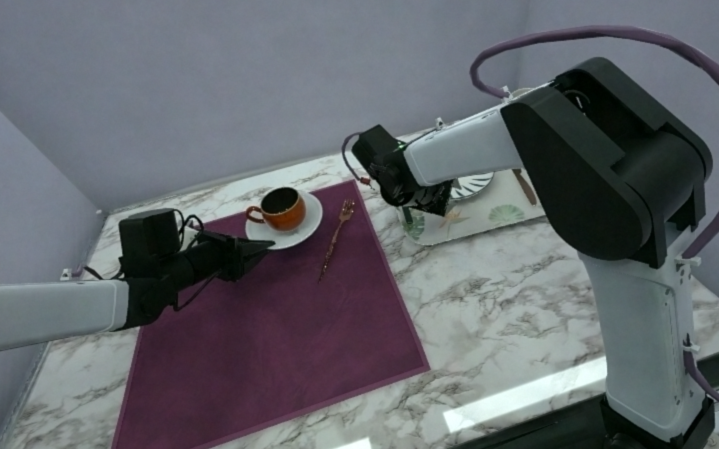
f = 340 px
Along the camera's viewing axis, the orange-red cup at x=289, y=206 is 27.3 inches out.
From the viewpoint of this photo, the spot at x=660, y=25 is 20.1 inches away.
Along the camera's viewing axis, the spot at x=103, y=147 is 32.5 inches out.
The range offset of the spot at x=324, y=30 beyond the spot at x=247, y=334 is 4.4 inches.
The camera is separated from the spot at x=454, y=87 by 35.0 inches.
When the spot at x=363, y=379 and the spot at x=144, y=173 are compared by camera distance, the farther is the spot at x=144, y=173.
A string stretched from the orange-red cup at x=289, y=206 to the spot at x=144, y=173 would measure 18.6 inches.
